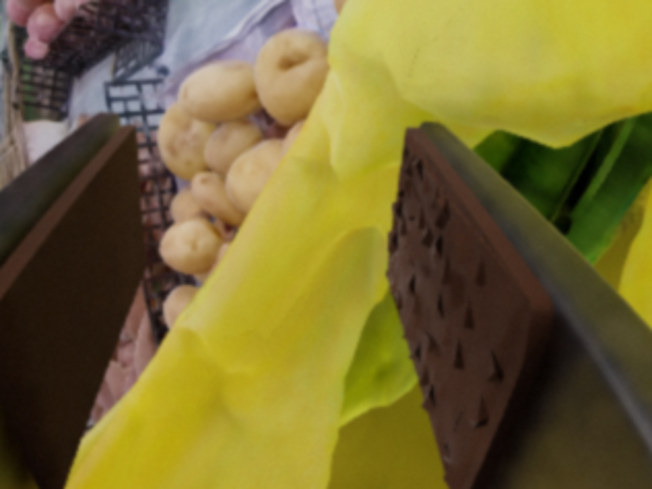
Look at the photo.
Looking from the camera, how much further away is pixel <223, 137> than pixel <273, 376>, in meters? -> roughly 0.456m
Depth reading at pixel <207, 75>, in meters? -> roughly 0.589m
Depth of pixel <300, 44> from the viewer, in meters? -> roughly 0.519m
